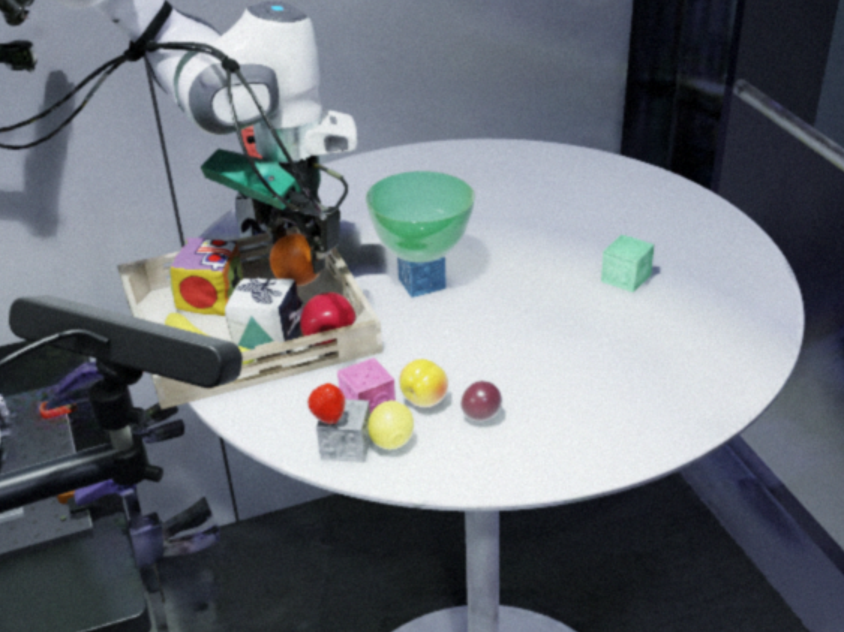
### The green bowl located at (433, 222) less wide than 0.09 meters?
No.

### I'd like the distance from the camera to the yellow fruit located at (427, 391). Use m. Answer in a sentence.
Its depth is about 1.42 meters.

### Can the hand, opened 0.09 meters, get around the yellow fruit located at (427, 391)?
Yes.

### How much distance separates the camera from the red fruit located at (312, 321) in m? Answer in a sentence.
It's 1.50 meters away.

